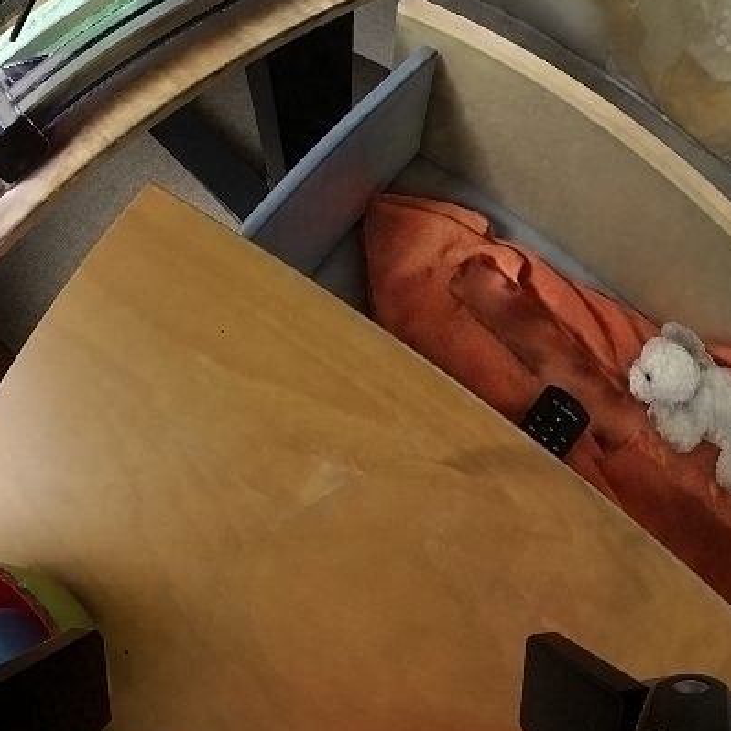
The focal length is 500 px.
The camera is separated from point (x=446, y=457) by 21 cm.
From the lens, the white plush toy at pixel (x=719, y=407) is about 36 cm away.
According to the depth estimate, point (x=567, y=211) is 44 cm from the camera.
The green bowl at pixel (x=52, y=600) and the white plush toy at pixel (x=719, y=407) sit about 49 cm from each other.
